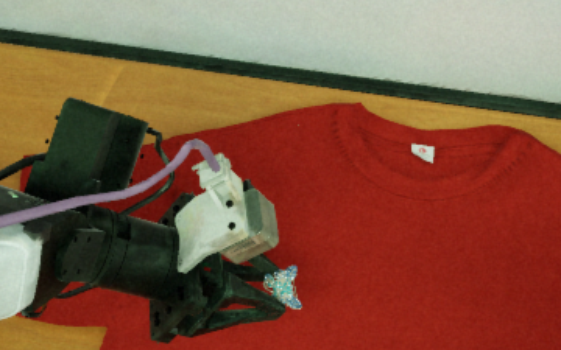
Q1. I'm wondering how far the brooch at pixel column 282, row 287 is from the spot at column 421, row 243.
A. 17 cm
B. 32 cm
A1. A.

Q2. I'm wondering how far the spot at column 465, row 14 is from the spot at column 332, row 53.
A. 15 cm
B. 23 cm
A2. A.

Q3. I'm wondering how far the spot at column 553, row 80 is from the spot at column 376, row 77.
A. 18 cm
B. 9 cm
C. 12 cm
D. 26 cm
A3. A.

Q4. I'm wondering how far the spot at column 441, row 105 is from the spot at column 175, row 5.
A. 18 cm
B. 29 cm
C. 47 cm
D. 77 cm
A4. B.

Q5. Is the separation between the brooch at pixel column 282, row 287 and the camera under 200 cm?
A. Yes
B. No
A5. A.

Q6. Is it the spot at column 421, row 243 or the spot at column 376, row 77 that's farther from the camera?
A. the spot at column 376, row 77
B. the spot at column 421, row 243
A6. A.

